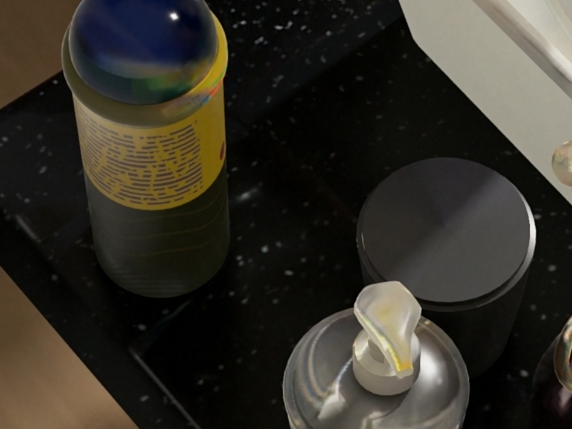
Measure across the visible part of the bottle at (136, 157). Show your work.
Physical size ≈ 6.5 cm
Edge pixels: (82, 162), (225, 150)
Size in the image = √((225 - 82)² + (162 - 150)²) = 144 px
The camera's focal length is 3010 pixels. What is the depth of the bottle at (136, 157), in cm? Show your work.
Distance = focal length · physical size / size in the image = 3010 · 6.5 / 144 = 135.9 cm
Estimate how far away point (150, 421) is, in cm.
142.1
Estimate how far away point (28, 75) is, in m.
2.473
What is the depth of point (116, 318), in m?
1.448
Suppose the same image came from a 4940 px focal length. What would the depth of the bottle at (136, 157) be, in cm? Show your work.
Distance = focal length · physical size / size in the image = 4940 · 6.5 / 144 = 223.0 cm
